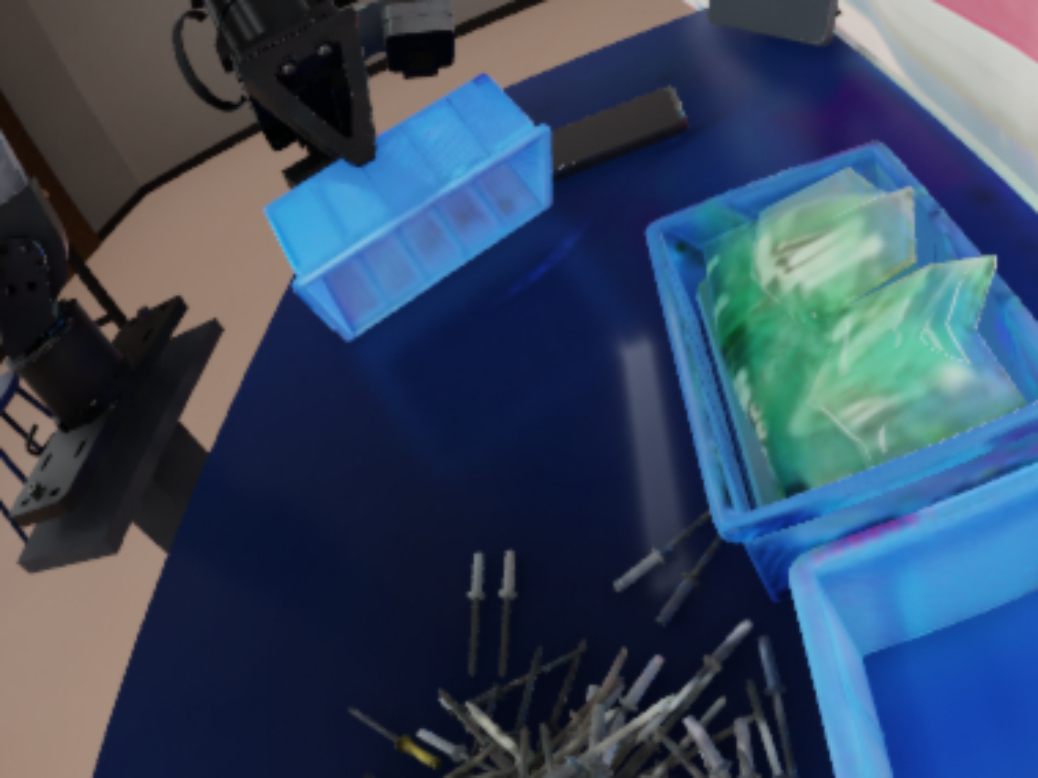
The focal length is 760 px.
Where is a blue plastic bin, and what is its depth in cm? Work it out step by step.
Position in the image: (469, 179)
Edges: (293, 283), (533, 123)
Apparent size = sqrt((533 - 293)^2 + (283 - 123)^2) = 288 px
True size: about 14.1 cm
Distance = focal length * true size / apparent size = 760 * 14.1 / 288 = 37.2 cm
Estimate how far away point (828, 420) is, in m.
0.190
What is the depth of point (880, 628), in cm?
16.5
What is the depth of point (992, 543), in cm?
15.2
